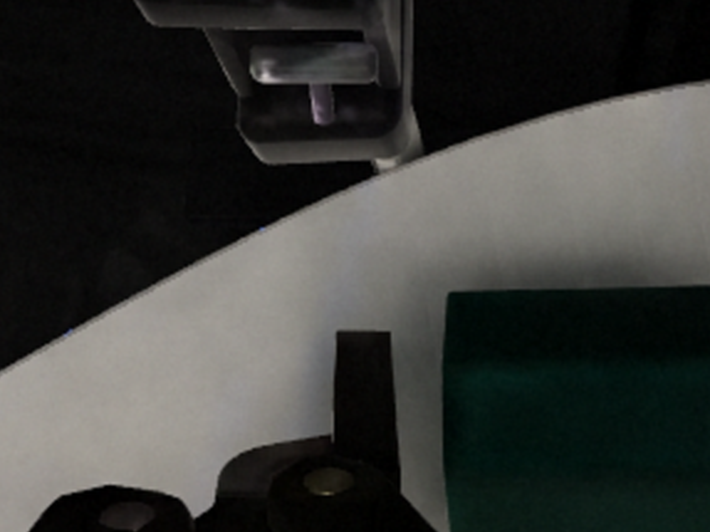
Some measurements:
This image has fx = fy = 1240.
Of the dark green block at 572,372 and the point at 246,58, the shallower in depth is the point at 246,58.
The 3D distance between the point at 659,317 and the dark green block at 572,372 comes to 1.5 cm.
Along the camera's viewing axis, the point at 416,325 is 20.7 cm out.
